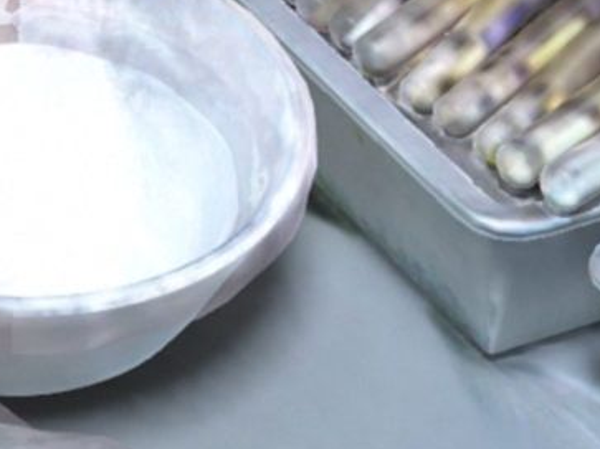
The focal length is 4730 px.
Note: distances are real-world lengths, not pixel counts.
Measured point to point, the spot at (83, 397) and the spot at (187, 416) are 0.1 ft apart.
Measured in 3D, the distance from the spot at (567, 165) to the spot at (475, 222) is 0.1 ft.
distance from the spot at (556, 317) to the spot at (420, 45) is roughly 0.3 ft
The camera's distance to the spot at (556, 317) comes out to 4.4 ft.
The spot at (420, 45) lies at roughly 4.4 ft from the camera.
